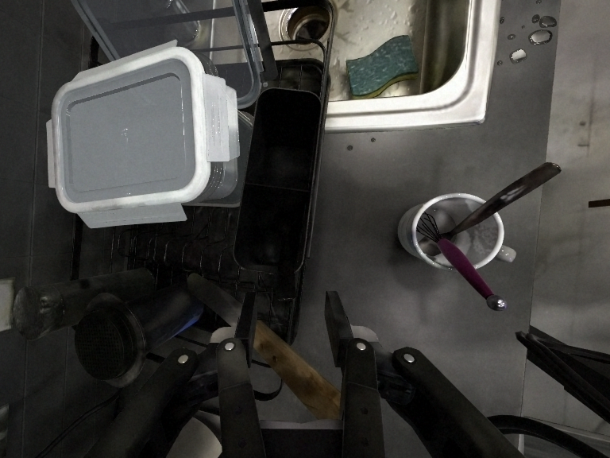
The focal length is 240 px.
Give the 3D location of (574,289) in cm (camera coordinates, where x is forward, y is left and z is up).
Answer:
(105.8, -101.4, -23.6)

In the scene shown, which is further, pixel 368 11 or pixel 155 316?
pixel 368 11

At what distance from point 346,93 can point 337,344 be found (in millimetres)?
481

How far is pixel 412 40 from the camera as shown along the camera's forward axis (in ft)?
1.497

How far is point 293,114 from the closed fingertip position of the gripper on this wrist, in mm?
176

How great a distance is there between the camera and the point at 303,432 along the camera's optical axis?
0.261ft

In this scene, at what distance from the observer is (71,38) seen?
310 mm

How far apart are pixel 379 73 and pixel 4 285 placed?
0.628 meters

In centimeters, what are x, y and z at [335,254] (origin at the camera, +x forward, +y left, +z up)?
(35.0, -3.7, -3.7)

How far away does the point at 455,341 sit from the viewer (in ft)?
1.067

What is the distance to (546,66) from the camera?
0.310 meters

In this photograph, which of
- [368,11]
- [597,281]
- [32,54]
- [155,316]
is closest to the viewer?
[155,316]

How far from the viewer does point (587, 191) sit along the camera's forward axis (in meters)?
1.052

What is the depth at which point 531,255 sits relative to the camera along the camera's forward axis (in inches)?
12.30

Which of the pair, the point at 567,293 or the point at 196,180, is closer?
the point at 196,180

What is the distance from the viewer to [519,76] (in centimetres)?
31.5

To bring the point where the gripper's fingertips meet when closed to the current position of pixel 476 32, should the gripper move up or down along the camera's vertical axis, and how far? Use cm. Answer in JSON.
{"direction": "up", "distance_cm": 28.4}

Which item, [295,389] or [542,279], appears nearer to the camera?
[295,389]

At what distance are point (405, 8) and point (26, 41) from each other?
0.584 m

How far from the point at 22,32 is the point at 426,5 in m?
0.608

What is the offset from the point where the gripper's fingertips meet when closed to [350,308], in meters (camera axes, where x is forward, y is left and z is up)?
(0.193, -0.069, -0.065)

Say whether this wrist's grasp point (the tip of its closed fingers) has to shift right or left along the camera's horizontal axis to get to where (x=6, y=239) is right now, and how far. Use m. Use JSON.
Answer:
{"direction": "left", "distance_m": 0.361}

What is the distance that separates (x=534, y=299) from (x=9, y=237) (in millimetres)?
1533

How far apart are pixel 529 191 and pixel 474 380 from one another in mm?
248

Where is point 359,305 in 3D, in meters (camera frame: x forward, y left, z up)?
(0.345, -0.068, -0.107)

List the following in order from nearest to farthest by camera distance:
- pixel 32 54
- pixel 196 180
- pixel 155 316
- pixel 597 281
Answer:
pixel 196 180 → pixel 155 316 → pixel 32 54 → pixel 597 281

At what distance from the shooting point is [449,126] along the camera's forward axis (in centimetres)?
32.5
